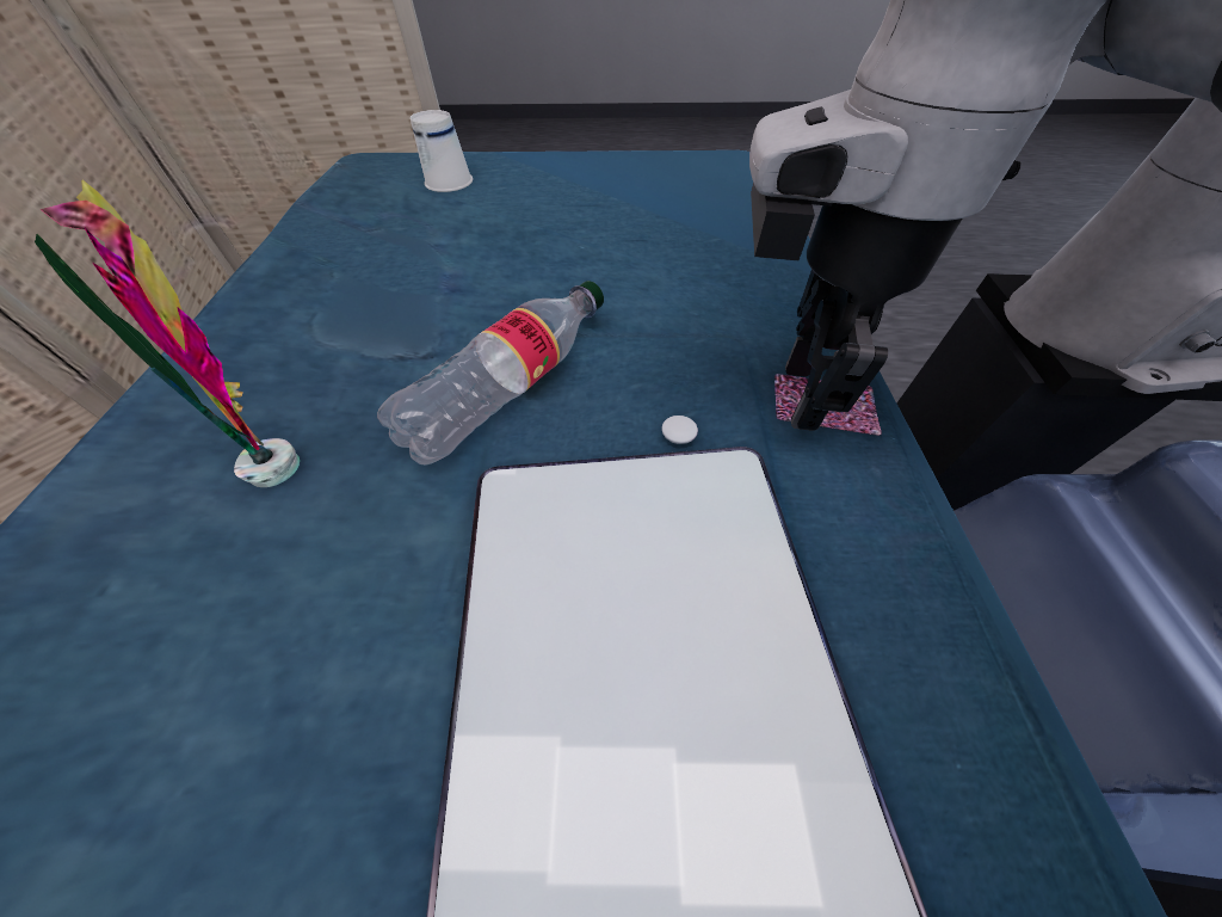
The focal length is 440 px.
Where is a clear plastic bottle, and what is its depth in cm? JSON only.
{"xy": [426, 424], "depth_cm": 32.4}
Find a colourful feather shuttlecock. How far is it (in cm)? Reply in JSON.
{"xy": [130, 262], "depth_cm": 25.2}
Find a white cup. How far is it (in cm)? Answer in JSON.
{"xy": [438, 141], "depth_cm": 64.1}
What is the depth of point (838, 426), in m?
0.383
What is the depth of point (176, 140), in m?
0.761
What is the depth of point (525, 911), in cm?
20.3
